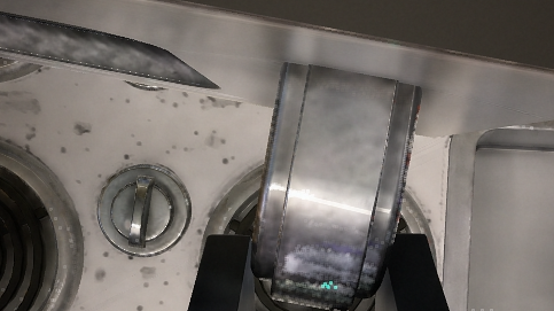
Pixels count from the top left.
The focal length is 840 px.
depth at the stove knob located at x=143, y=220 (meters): 0.471
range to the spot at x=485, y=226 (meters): 0.545
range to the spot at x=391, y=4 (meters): 0.075
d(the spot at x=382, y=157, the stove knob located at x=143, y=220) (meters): 0.377
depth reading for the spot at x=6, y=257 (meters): 0.479
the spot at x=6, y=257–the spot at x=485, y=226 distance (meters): 0.296
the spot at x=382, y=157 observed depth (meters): 0.106
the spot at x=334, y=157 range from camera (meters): 0.107
